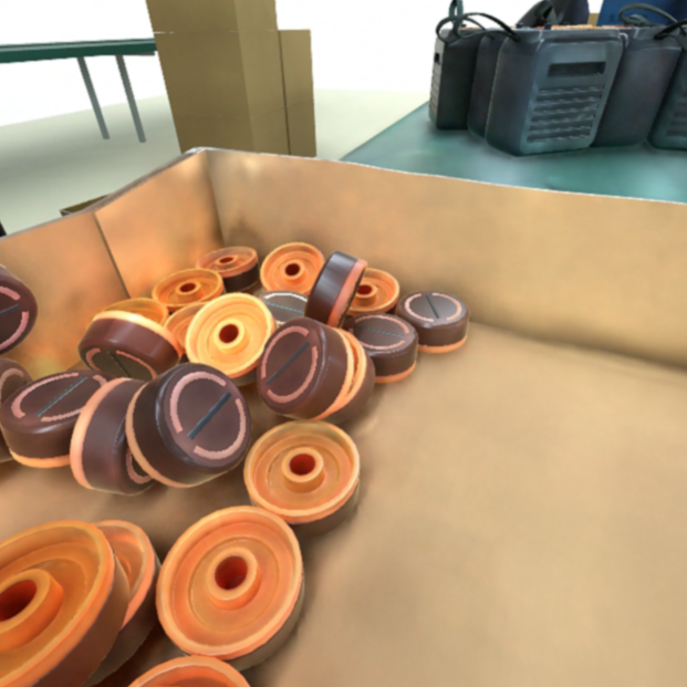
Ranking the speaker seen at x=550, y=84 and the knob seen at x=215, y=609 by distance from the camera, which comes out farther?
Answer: speaker
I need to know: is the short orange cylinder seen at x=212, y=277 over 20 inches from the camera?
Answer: No.
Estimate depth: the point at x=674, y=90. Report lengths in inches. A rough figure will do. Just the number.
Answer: 14
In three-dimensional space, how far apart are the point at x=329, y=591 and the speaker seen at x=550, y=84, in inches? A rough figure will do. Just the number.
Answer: 16
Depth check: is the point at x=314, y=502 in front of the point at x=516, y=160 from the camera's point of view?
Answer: Yes.
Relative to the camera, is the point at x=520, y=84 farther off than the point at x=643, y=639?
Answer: Yes.
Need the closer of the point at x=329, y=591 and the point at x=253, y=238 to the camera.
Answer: point at x=329, y=591
